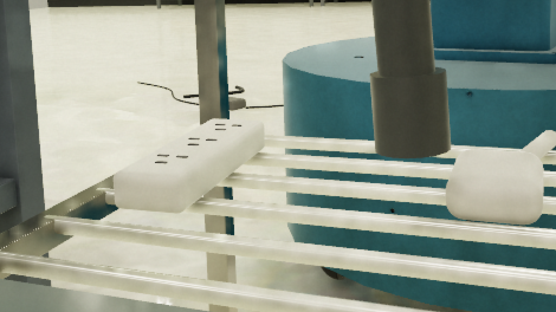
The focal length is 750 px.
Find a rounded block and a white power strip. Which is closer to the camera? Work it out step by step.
Rounded block: pixel (490, 187), depth ≈ 47.5 cm
White power strip: pixel (195, 150), depth ≈ 58.3 cm
Comparison: 47.5 < 58.3
Answer: rounded block
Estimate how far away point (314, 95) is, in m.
0.85
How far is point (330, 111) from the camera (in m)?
0.83
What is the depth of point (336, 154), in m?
0.83
